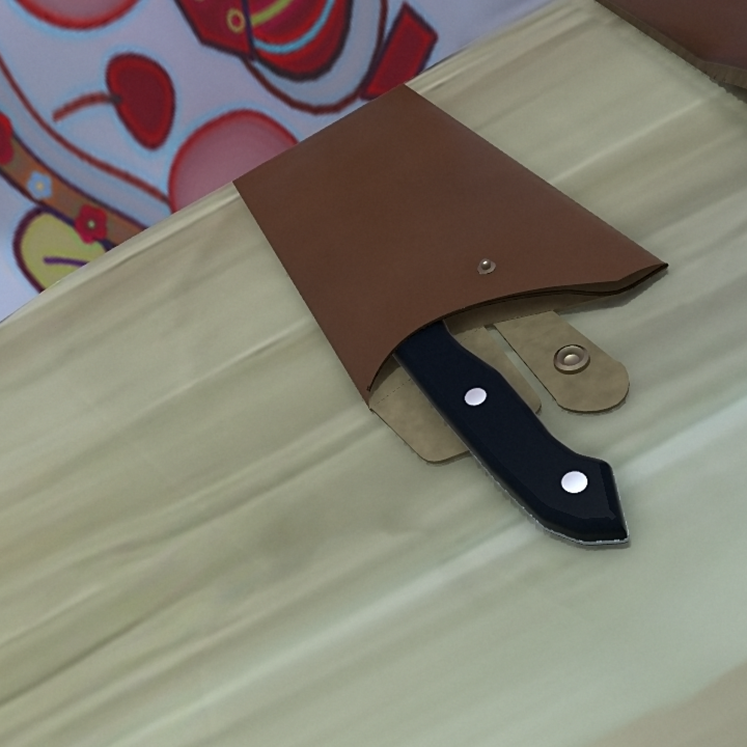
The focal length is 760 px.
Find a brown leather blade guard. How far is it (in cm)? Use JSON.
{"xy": [371, 215], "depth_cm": 36.0}
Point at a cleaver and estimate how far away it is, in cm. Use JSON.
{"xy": [537, 464], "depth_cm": 23.8}
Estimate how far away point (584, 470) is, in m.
0.230
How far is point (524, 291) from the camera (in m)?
0.285
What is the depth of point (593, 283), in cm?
28.8
